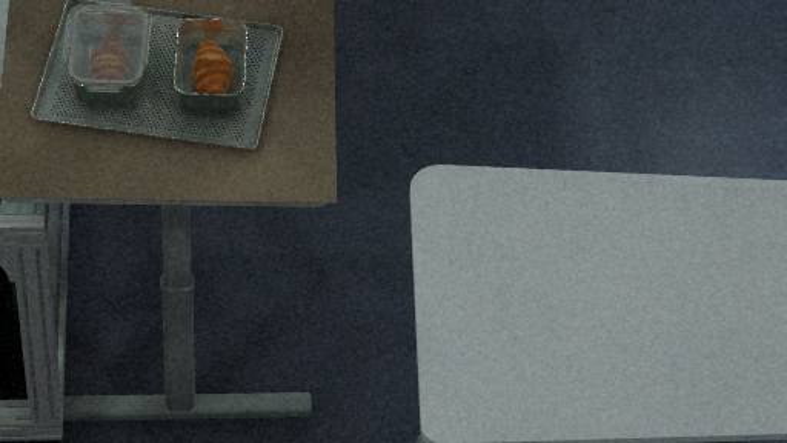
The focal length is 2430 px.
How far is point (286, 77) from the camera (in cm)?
442.8
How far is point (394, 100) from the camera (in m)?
5.603
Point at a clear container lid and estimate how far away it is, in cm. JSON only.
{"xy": [119, 62], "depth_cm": 433.1}
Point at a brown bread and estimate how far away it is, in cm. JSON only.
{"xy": [211, 68], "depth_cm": 436.4}
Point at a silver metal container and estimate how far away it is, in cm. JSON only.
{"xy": [129, 94], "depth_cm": 433.2}
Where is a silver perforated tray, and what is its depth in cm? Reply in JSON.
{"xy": [51, 88], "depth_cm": 437.6}
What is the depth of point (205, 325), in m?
5.164
